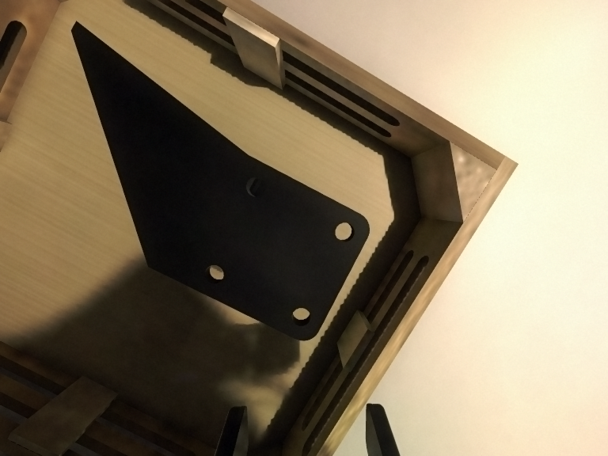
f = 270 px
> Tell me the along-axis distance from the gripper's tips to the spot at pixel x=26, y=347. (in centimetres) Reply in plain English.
The along-axis distance from the fingertips to the spot at pixel x=26, y=347 works out to 8.4 cm.
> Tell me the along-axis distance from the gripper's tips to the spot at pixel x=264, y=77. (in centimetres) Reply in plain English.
The along-axis distance from the fingertips to the spot at pixel x=264, y=77 works out to 10.2 cm.
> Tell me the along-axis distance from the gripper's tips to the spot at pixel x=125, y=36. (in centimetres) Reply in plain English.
The along-axis distance from the fingertips to the spot at pixel x=125, y=36 works out to 10.7 cm.
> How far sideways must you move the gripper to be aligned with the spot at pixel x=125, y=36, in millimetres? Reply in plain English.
Taken left-right from the claw, the spot at pixel x=125, y=36 is located 121 mm left.
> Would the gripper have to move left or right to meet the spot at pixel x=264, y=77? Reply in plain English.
Horizontally, the spot at pixel x=264, y=77 is offset from the gripper to the left.
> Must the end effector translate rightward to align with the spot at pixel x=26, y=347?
No
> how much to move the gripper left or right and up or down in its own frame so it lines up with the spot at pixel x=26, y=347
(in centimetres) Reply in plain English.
Aligning the claw with the spot at pixel x=26, y=347 in the end effector's frame takes 20.7 cm left and 2.6 cm down.
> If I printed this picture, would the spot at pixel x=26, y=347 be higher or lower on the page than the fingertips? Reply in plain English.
The spot at pixel x=26, y=347 is higher in the picture.
